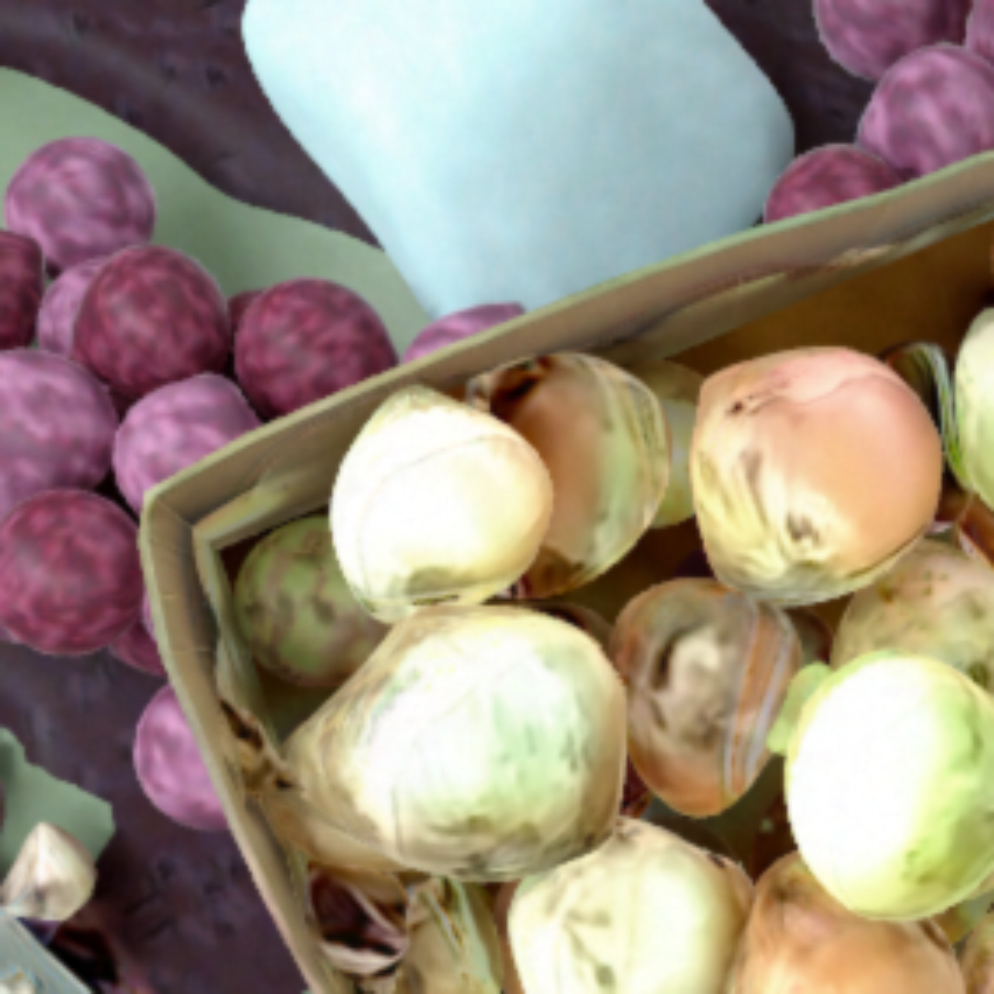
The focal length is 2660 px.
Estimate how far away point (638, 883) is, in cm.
94.3
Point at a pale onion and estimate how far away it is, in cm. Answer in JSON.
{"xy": [890, 813], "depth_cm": 90.9}
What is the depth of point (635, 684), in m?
0.962
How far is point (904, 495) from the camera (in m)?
0.975
